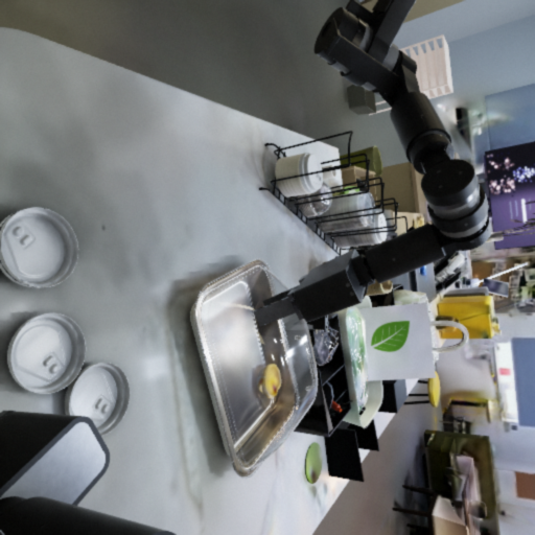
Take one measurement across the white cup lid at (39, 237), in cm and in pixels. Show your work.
Actual size ≈ 9.3 cm
Edges: (39, 208), (39, 287)
Size in the image = 287 - 208 = 79 px
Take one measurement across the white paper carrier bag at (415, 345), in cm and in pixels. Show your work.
Actual size ≈ 20.2 cm
Edges: (412, 304), (419, 378)
Size in the image = √((419 - 412)² + (378 - 304)²) = 74 px
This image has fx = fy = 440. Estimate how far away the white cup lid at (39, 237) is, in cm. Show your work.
Distance = focal length × actual size / size in the image = 440 × 9.3 / 79 = 51.8 cm
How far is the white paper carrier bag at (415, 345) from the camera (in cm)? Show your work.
Distance = focal length × actual size / size in the image = 440 × 20.2 / 74 = 120.1 cm
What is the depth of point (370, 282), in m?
0.571
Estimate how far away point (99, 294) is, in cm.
59.9
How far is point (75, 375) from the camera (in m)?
0.539
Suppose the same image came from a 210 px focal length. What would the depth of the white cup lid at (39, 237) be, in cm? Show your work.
Distance = focal length × actual size / size in the image = 210 × 9.3 / 79 = 24.7 cm
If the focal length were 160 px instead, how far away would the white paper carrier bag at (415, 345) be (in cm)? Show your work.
Distance = focal length × actual size / size in the image = 160 × 20.2 / 74 = 43.7 cm
